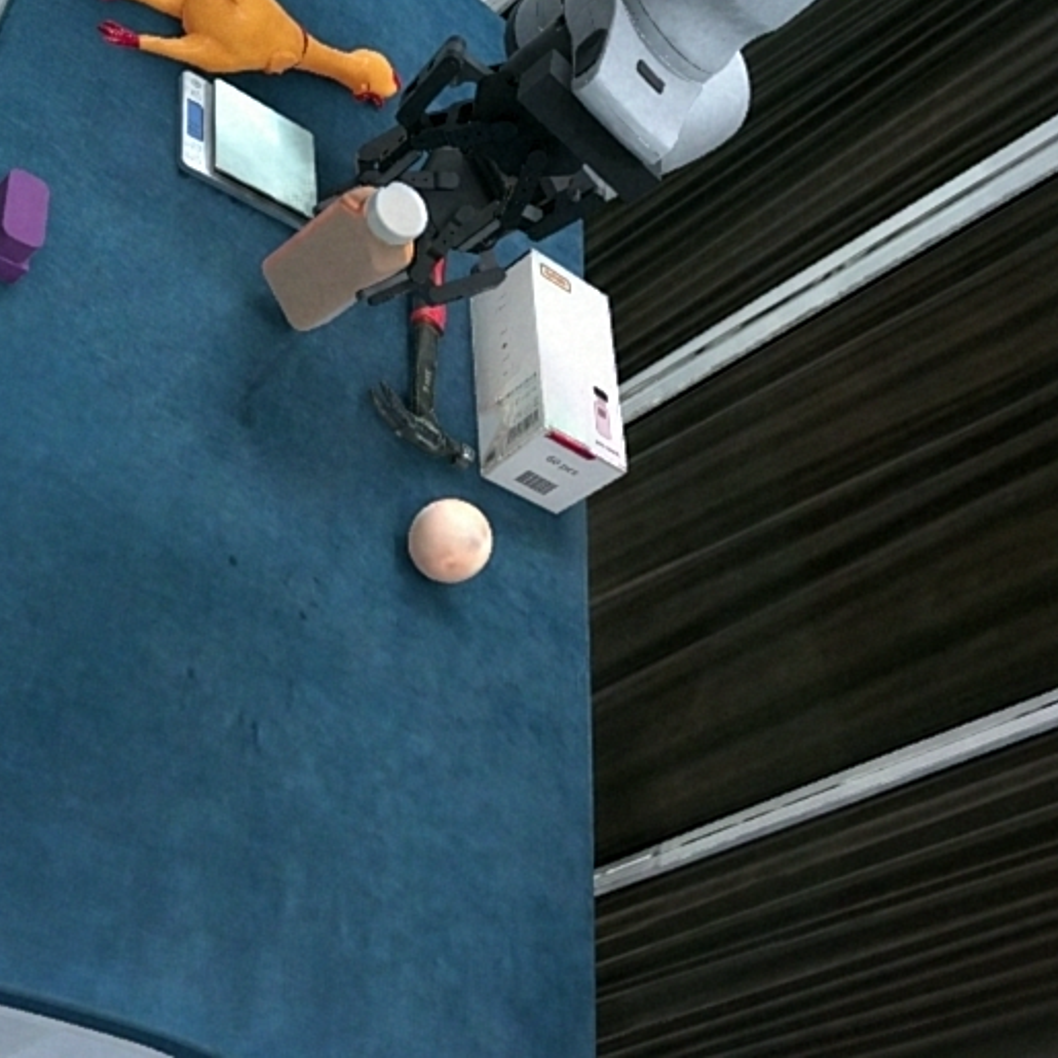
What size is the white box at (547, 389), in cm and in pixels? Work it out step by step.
Real size ~ 23.8 cm
Edge pixels: (536, 251), (557, 513)
Apparent size = sqrt((557 - 536)**2 + (513 - 251)**2) = 263 px
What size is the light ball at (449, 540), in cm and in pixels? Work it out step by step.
Real size ~ 6.1 cm
Edge pixels: (421, 569), (479, 511)
Apparent size = sqrt((479 - 421)**2 + (569 - 511)**2) = 82 px
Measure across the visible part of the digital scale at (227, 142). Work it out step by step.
Real size ~ 12.3 cm
Edge pixels: (178, 113), (316, 184)
Apparent size = sqrt((316 - 178)**2 + (184 - 113)**2) = 155 px
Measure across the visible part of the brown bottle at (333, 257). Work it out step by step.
Real size ~ 5.9 cm
Edge pixels: (309, 224), (357, 290)
Apparent size = sqrt((357 - 309)**2 + (290 - 224)**2) = 82 px
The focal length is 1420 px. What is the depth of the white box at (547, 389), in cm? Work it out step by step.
Depth = focal length * real size / apparent size = 1420 * 23.8 / 263 = 128.5 cm
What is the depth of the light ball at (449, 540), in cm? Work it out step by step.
Depth = focal length * real size / apparent size = 1420 * 6.1 / 82 = 105.6 cm
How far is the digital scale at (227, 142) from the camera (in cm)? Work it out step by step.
Depth = focal length * real size / apparent size = 1420 * 12.3 / 155 = 112.7 cm
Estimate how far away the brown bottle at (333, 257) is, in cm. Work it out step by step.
Depth = focal length * real size / apparent size = 1420 * 5.9 / 82 = 102.2 cm
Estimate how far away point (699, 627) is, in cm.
134.3
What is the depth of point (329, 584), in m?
1.010
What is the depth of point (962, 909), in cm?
95.2
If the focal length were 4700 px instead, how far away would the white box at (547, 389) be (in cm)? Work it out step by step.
Depth = focal length * real size / apparent size = 4700 * 23.8 / 263 = 425.3 cm
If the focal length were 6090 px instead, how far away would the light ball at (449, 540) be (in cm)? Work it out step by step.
Depth = focal length * real size / apparent size = 6090 * 6.1 / 82 = 453.0 cm
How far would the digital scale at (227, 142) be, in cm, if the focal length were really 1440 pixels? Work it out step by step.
Depth = focal length * real size / apparent size = 1440 * 12.3 / 155 = 114.3 cm
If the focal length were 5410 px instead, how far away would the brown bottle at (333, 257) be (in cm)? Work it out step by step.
Depth = focal length * real size / apparent size = 5410 * 5.9 / 82 = 389.3 cm
